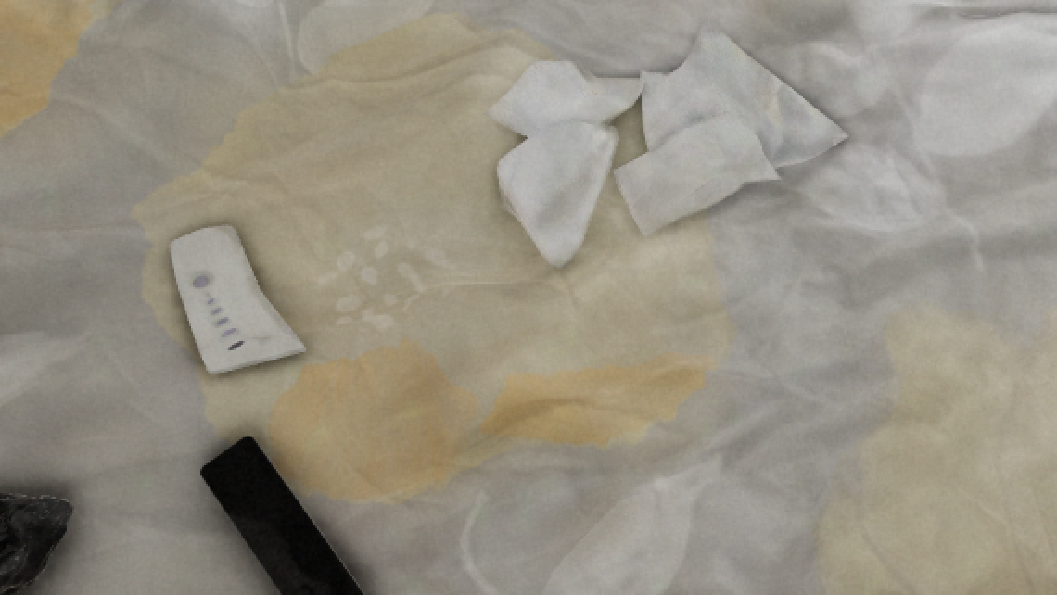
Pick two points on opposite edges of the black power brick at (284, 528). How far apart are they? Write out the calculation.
Physical size ≈ 4.6 cm
Endpoints: (252, 551), (307, 512)
Size in pixels = √((307 − 252)² + (551 − 512)²) = 67 px
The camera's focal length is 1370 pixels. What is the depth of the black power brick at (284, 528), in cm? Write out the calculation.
Distance = focal length × physical size ÷ size in pixels = 1370 × 4.6 ÷ 67 = 94.1 cm
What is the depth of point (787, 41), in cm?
112.1
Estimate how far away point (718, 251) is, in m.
1.071
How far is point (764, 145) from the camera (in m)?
1.091
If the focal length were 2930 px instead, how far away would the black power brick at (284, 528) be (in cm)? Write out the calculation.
Distance = focal length × physical size ÷ size in pixels = 2930 × 4.6 ÷ 67 = 201.2 cm
